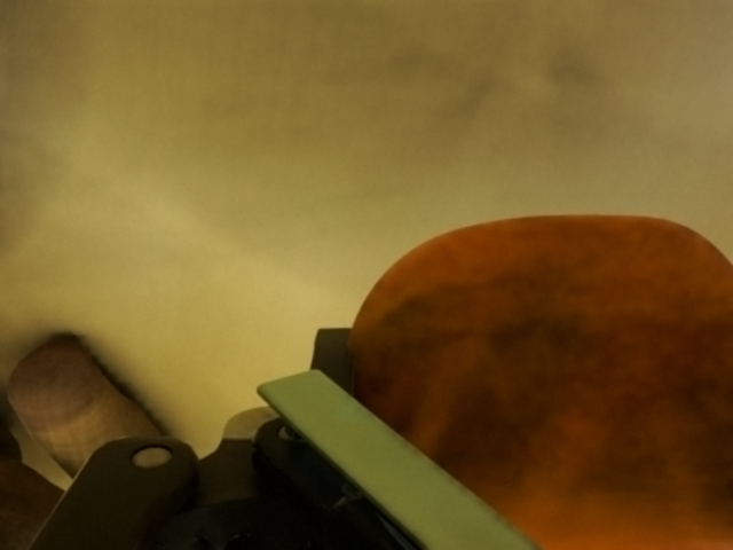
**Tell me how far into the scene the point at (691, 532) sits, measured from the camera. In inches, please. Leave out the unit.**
4.7

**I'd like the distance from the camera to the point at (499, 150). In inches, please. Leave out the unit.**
8.0

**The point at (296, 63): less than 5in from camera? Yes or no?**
no

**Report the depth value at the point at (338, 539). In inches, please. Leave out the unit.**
3.9

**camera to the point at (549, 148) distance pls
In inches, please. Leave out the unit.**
8.0

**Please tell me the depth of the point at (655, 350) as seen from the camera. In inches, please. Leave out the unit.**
4.6

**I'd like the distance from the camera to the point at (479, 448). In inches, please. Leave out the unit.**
4.8

